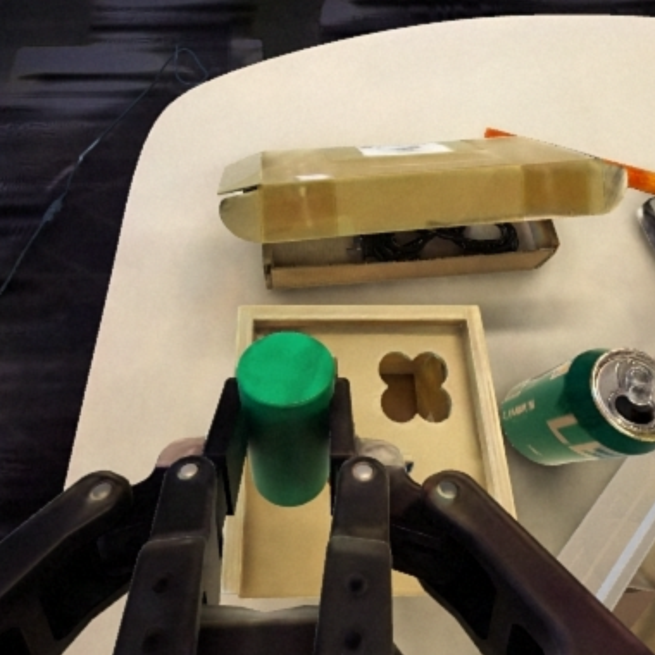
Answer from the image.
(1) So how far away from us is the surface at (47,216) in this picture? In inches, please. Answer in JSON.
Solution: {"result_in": 48.7}
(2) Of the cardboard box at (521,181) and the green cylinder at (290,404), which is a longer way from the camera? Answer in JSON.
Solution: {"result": "cardboard box"}
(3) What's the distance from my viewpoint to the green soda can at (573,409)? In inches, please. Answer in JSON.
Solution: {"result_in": 10.9}
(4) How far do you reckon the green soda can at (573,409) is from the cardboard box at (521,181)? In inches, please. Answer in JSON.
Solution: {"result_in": 6.3}
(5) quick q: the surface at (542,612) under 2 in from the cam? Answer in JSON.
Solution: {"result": false}
